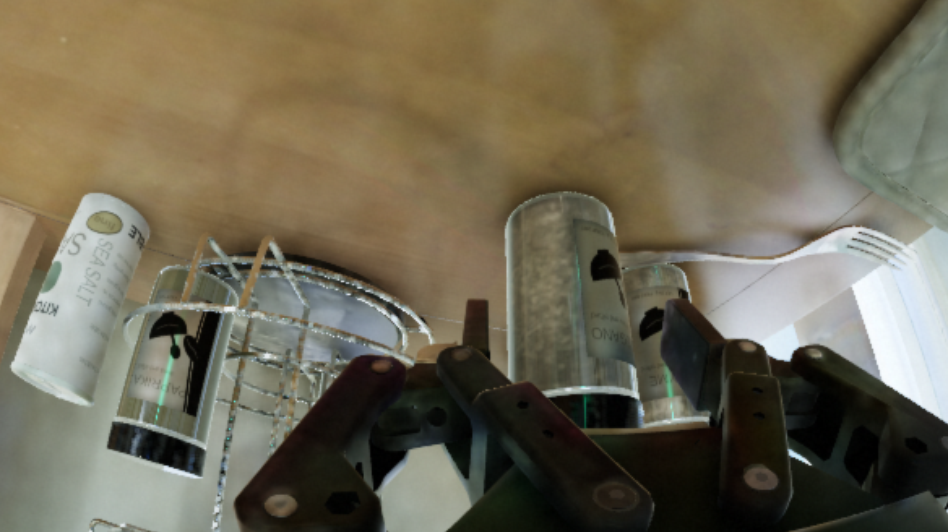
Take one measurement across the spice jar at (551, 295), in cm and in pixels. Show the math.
Physical size: about 4.1 cm
Opposite edges: (506, 297), (624, 294)
Size in pixels = sqrt((624 - 506)^2 + (297 - 294)^2) = 118 px
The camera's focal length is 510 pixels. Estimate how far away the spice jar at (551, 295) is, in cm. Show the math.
Distance = focal length * physical size / size in pixels = 510 * 4.1 / 118 = 17.7 cm
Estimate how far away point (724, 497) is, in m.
0.064
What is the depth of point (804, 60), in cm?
13.5
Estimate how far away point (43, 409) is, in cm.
23.5
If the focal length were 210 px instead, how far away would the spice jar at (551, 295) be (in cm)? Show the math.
Distance = focal length * physical size / size in pixels = 210 * 4.1 / 118 = 7.3 cm
